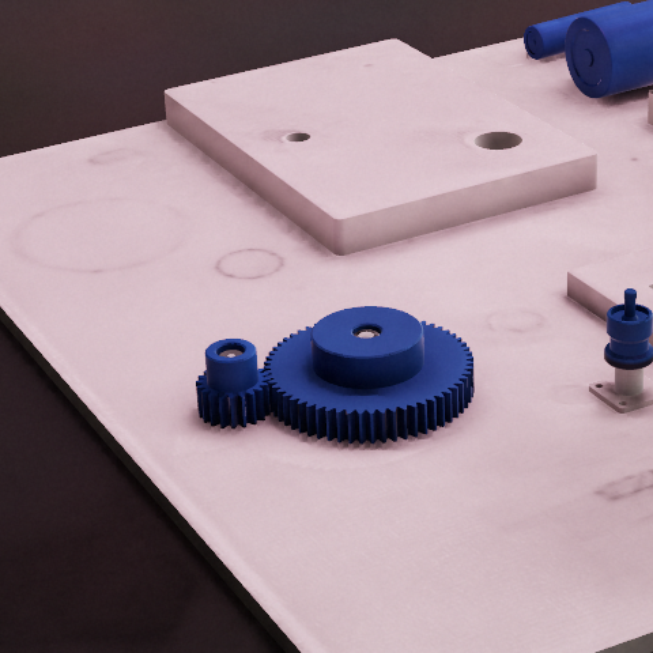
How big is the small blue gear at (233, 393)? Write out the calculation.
Actual span ≈ 2.7 cm
Edges: (233, 339), (233, 428)
Span in pixels = 428 - 339 = 89 px
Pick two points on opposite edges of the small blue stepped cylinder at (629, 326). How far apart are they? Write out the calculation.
Actual span ≈ 2.4 cm
Edges: (629, 288), (629, 369)
Span in pixels = 369 - 288 = 81 px
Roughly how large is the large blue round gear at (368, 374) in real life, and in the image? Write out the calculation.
Actual span ≈ 6.0 cm
Edges: (268, 381), (473, 368)
Span in pixels = sqrt((473 - 268)^2 + (381 - 368)^2) = 205 px
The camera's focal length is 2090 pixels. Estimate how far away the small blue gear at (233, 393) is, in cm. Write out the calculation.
Distance from the camera = focal length * actual span / span in pixels = 2090 * 2.7 / 89 = 63.4 cm
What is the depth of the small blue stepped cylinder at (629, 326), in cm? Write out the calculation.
Distance from the camera = focal length * actual span / span in pixels = 2090 * 2.4 / 81 = 61.9 cm
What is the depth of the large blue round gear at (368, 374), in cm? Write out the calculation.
Distance from the camera = focal length * actual span / span in pixels = 2090 * 6.0 / 205 = 61.2 cm
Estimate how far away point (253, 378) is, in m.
0.611
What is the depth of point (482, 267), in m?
0.697
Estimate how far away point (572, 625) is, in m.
0.514
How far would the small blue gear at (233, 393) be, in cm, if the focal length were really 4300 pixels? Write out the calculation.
Distance from the camera = focal length * actual span / span in pixels = 4300 * 2.7 / 89 = 130.4 cm
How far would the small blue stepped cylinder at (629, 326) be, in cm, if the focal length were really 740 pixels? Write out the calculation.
Distance from the camera = focal length * actual span / span in pixels = 740 * 2.4 / 81 = 21.9 cm
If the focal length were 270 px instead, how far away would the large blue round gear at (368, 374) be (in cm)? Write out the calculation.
Distance from the camera = focal length * actual span / span in pixels = 270 * 6.0 / 205 = 7.9 cm
